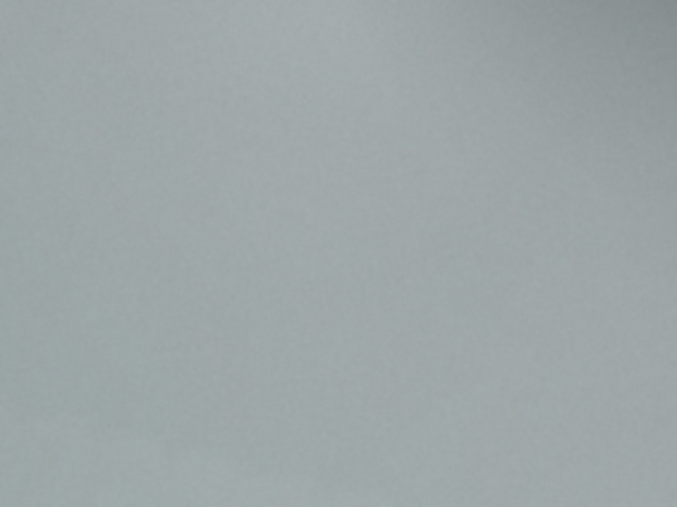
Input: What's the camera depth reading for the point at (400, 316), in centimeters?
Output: 48.2 centimetres.
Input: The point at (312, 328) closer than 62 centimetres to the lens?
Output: Yep.
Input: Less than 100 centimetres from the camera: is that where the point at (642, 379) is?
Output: Yep.
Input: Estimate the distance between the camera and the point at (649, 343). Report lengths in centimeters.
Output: 49.1 centimetres.
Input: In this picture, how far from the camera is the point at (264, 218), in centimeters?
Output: 48.3 centimetres.
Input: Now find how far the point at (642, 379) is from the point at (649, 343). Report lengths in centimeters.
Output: 0.4 centimetres.
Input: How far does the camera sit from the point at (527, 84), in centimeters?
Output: 50.3 centimetres.
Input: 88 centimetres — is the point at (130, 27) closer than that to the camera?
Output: Yep.
